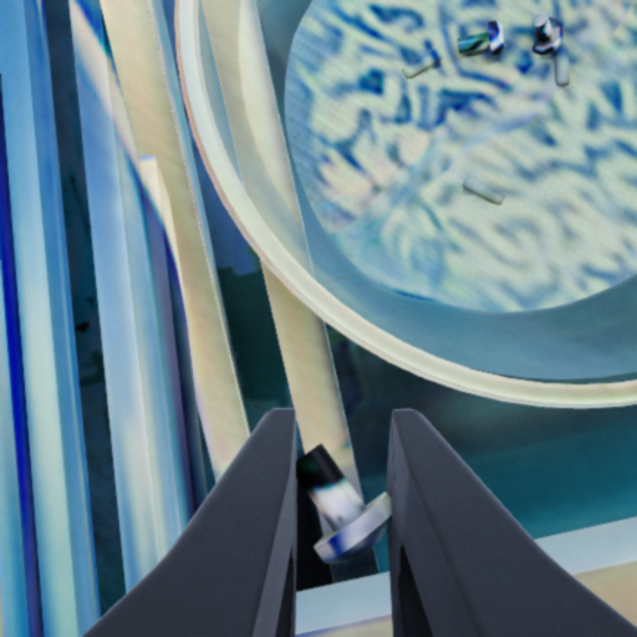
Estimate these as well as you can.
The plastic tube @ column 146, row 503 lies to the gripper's left.
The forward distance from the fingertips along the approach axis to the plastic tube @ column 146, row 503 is 3.5cm.
